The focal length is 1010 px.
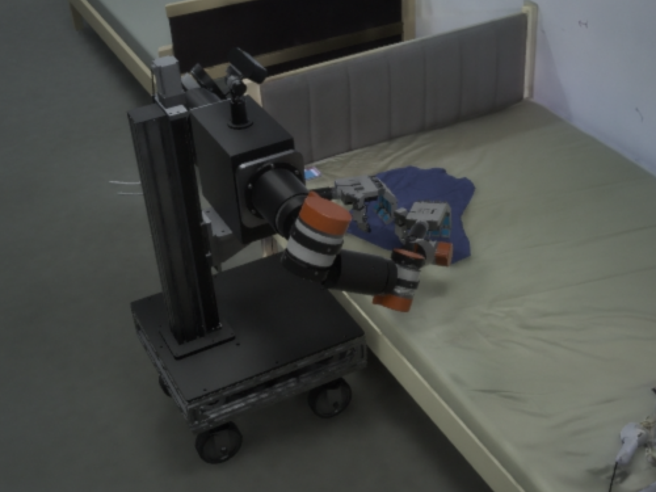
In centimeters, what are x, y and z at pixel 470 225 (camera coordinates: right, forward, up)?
(46.6, 330.9, 6.9)

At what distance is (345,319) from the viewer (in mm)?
3060

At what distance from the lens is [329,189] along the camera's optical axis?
3187 mm

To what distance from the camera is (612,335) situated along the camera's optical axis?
9.258ft

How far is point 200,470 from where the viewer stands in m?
3.088

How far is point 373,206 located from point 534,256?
1.922 feet

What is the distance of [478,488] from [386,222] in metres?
0.893

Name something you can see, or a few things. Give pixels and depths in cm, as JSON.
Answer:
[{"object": "grey padded headboard", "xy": [348, 116], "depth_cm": 367.0}]

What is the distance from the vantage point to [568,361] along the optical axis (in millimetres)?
2751

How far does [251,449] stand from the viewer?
3144 mm

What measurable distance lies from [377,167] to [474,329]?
3.149 ft

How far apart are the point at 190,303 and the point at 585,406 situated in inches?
45.03

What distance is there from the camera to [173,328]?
2983 mm

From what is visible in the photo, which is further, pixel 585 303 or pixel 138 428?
pixel 138 428

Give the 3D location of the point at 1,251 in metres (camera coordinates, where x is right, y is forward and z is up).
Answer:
(-1.313, 4.139, -0.021)

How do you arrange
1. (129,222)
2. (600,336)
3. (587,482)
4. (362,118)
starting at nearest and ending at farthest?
(587,482)
(600,336)
(362,118)
(129,222)

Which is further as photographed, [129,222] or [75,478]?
[129,222]

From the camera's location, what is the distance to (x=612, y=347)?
2782 millimetres
